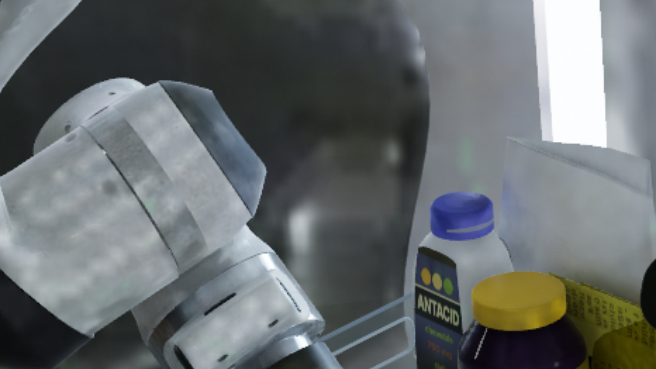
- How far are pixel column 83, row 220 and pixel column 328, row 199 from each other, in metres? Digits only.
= 1.36
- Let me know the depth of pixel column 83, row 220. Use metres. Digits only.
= 1.99
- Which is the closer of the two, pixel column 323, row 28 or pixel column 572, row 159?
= pixel column 572, row 159
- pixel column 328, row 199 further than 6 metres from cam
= No
